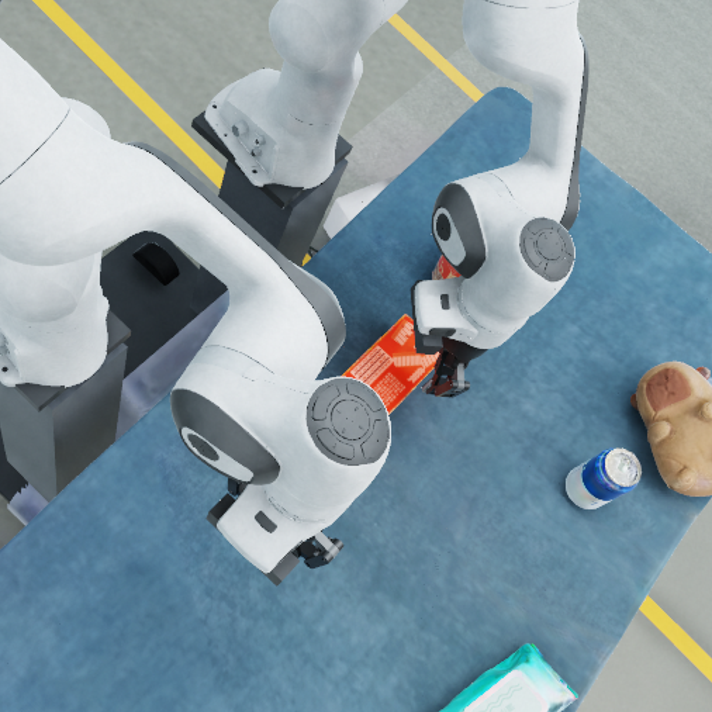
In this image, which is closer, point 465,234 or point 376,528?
point 465,234

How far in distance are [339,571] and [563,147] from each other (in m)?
0.610

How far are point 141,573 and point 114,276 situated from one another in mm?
1071

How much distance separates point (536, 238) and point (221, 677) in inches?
25.78

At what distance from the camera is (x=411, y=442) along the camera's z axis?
1.340 meters

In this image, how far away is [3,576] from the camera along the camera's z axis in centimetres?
110.4

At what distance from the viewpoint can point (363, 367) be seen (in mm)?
1309

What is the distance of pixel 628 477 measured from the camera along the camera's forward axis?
1291mm

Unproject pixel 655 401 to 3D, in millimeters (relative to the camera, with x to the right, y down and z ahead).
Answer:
(444, 69, 1400)

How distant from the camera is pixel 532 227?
3.290 ft

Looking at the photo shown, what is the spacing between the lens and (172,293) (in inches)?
82.74

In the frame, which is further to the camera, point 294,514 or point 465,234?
point 465,234

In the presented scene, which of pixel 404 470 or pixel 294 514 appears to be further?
pixel 404 470

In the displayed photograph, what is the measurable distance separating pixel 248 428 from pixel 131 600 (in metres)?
0.540

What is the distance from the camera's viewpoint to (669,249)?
1631 mm

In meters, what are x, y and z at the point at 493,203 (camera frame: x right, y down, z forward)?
(0.152, -0.169, 1.036)

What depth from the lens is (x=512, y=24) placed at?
895mm
